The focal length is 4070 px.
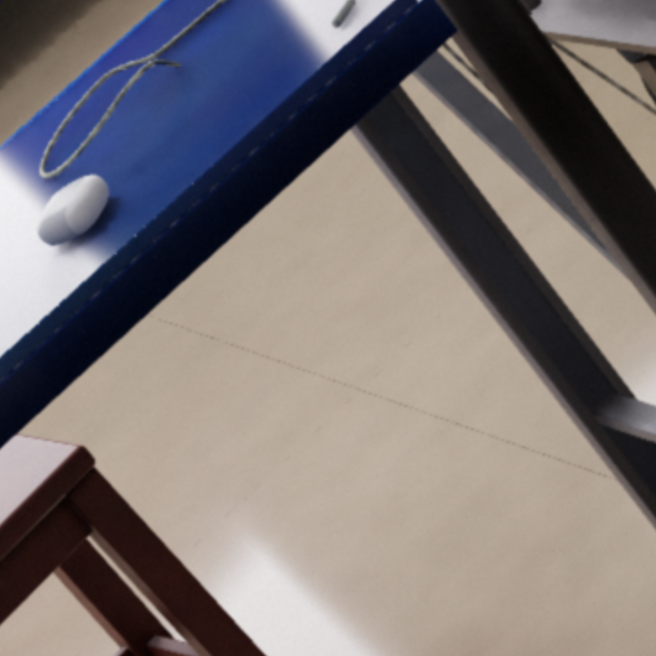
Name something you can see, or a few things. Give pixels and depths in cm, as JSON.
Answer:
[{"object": "white earphone case", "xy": [67, 212], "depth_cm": 298.7}]

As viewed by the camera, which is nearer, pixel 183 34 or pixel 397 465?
pixel 183 34

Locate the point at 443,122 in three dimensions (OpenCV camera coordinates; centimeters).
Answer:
(13.6, -24.2, 480.0)

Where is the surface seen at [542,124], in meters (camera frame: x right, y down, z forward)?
(0.160, -0.152, 3.040)

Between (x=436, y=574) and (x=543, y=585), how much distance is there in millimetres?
180

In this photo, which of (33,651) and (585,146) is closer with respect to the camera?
(585,146)

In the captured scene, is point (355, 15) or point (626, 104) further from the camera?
point (626, 104)

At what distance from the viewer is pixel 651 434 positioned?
3439mm

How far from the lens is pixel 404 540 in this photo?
3.97 metres

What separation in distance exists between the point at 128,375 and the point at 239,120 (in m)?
1.82

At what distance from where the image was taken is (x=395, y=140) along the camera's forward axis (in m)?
3.45

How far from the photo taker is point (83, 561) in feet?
11.85

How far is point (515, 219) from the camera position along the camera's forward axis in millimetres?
4434

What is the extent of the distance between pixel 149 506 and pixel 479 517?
62.4 cm

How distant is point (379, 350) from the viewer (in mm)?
4382

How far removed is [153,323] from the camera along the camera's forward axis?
15.977 feet

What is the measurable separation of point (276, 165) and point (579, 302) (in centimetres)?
123.7

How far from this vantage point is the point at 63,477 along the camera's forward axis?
3.40 metres
